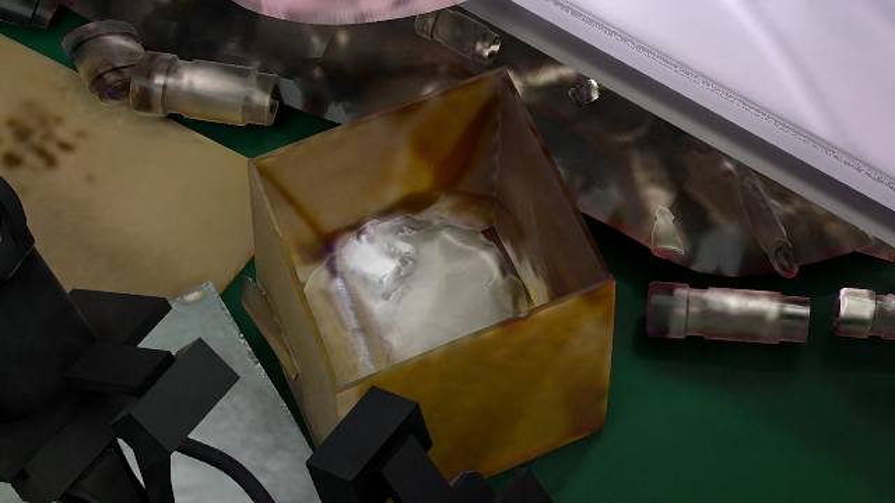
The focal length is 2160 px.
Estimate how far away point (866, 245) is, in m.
1.21
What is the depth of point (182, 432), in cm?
80.4
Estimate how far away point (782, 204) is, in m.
1.19
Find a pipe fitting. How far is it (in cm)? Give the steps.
Pixel: (251, 91)
Edge pixels: (200, 120), (209, 61)
Size in pixels = sqrt((209 - 200)**2 + (120 - 61)**2) = 60 px
Real size ~ 3.5 cm
Depth = focal length * real size / size in pixels = 2160 * 3.5 / 60 = 126.0 cm
